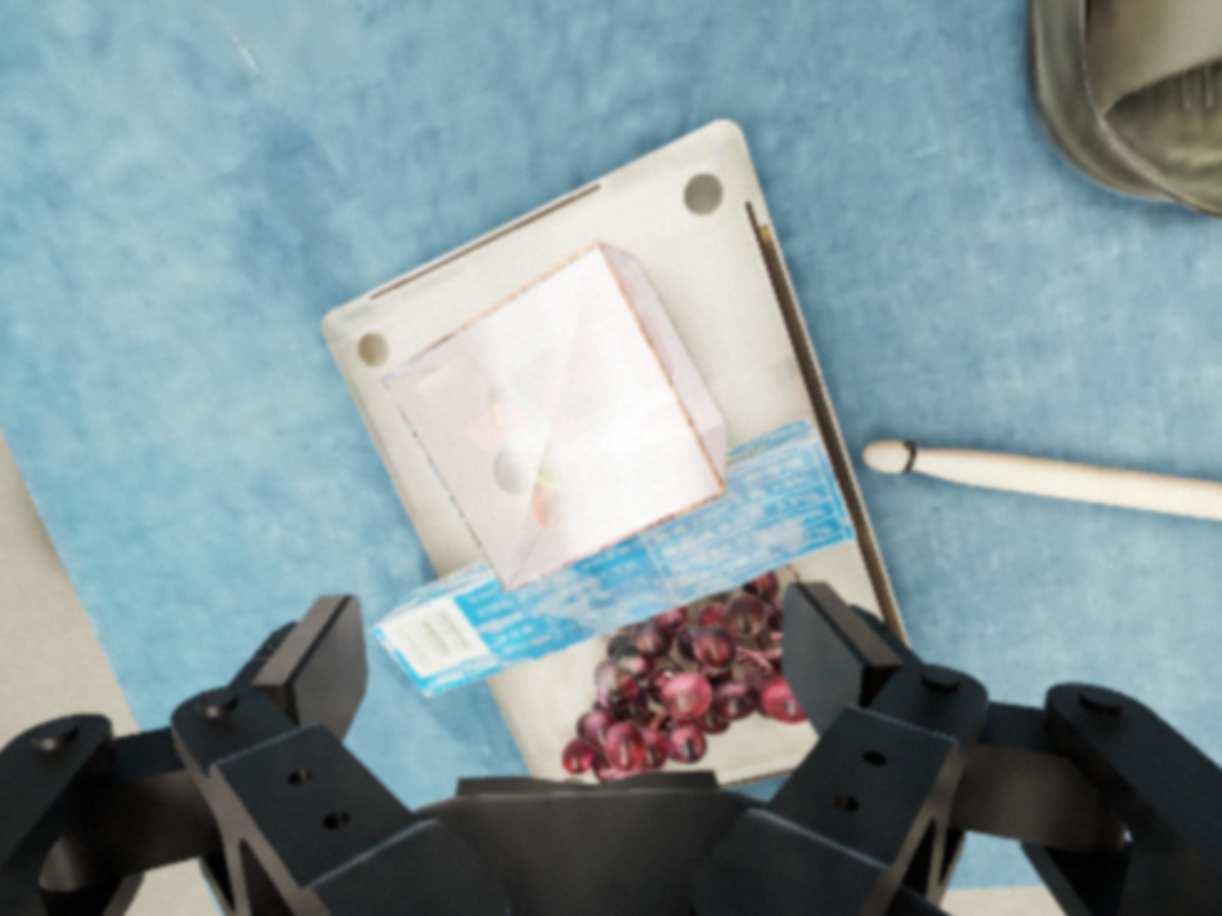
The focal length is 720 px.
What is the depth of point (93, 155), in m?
0.353
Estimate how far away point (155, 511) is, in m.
0.407
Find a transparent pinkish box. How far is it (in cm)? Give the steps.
Position in the image: (613, 399)
Edge pixels: (498, 301), (635, 535)
Size in pixels = sqrt((635 - 498)^2 + (535 - 301)^2) = 271 px
Actual size: about 8.2 cm
Distance = focal length * actual size / size in pixels = 720 * 8.2 / 271 = 21.8 cm
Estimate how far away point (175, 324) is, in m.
0.371
